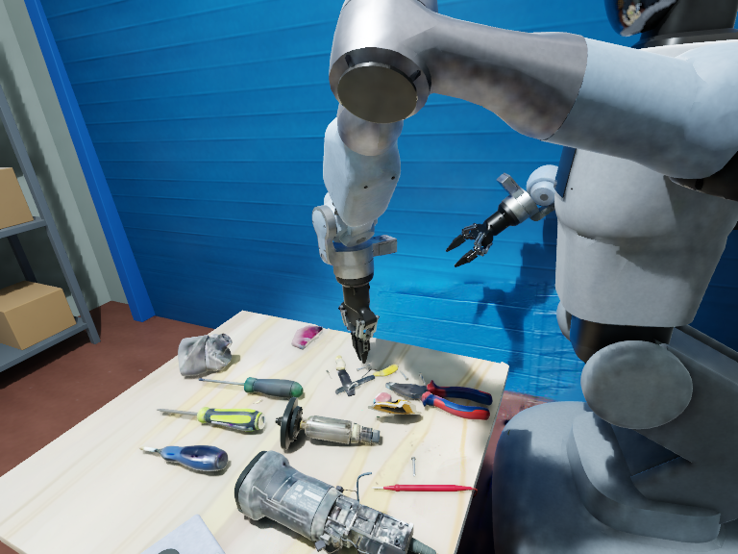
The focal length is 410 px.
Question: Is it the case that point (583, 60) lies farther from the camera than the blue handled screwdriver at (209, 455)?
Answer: nope

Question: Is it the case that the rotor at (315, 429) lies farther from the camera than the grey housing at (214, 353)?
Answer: nope

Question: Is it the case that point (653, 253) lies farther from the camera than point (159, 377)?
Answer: nope

